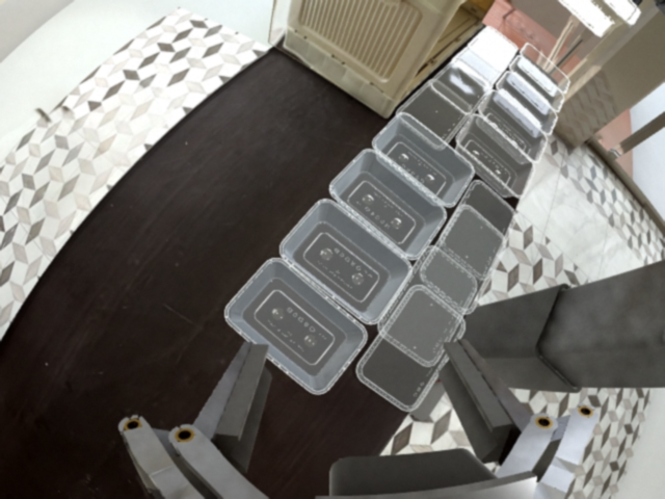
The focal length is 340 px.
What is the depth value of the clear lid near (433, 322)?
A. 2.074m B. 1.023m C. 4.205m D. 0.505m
D. 0.505m
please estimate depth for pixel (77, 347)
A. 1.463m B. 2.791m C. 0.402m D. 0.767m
C. 0.402m
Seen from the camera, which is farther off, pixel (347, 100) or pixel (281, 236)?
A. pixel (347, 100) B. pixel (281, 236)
A. pixel (347, 100)
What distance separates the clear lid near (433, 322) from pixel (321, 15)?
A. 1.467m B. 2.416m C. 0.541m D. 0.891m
C. 0.541m
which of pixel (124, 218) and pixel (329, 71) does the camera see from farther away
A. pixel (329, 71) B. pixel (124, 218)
A. pixel (329, 71)
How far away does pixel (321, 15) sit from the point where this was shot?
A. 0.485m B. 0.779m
A. 0.485m
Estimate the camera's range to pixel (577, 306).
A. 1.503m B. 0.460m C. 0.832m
B. 0.460m
